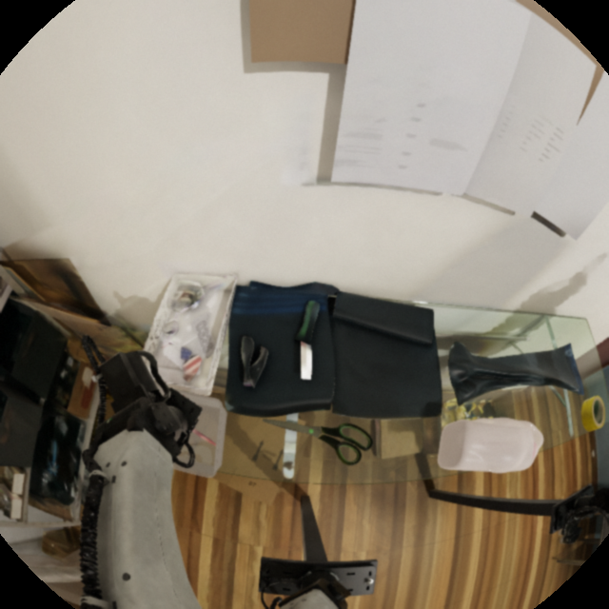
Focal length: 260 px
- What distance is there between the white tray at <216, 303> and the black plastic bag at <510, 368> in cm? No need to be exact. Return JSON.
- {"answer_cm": 72}
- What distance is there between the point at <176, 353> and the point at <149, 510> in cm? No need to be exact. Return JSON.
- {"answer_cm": 43}
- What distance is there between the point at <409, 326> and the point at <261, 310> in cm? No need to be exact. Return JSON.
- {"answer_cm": 32}
